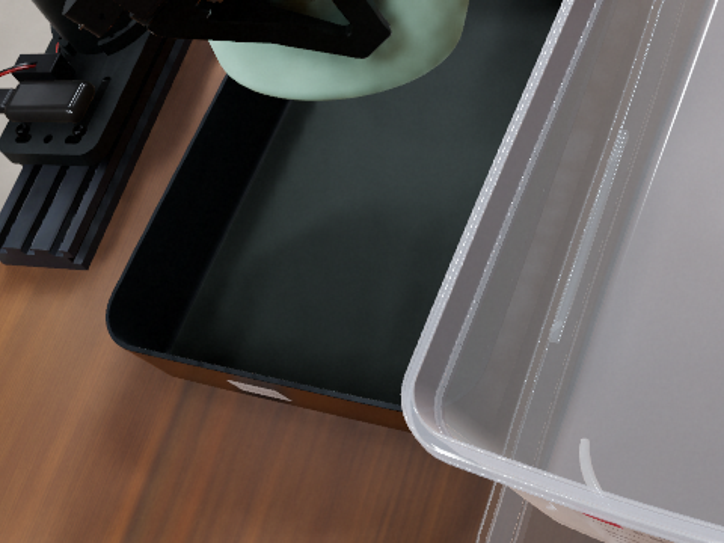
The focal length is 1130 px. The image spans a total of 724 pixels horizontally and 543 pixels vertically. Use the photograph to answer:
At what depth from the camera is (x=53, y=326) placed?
1.898ft

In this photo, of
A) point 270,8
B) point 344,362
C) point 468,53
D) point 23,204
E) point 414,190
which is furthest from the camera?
point 23,204

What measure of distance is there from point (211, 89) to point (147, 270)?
0.484 ft

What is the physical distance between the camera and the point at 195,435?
509 millimetres

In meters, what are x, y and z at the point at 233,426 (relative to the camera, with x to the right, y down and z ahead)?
(-0.058, 0.069, 0.505)

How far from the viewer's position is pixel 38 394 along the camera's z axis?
0.557m

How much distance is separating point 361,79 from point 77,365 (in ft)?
0.756

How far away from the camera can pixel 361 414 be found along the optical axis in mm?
458

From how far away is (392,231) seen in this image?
52.5 centimetres

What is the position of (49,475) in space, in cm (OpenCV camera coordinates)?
(-14.7, 9.6, 52.8)

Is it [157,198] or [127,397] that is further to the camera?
[157,198]

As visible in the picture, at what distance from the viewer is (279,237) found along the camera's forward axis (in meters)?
0.548

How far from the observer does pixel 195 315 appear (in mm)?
542

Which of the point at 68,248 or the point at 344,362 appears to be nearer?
the point at 344,362

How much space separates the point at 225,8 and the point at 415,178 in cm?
17.7

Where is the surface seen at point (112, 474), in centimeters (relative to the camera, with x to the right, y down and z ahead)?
(-11.4, 9.3, 51.5)

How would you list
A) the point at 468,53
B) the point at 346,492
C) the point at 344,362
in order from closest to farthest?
the point at 346,492 < the point at 344,362 < the point at 468,53

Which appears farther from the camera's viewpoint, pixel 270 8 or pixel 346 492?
pixel 346 492

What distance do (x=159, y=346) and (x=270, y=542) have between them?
11.7cm

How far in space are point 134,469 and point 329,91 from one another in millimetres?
203

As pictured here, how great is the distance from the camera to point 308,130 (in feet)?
1.904

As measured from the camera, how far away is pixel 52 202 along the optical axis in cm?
60.9

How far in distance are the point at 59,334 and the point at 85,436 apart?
0.218 ft
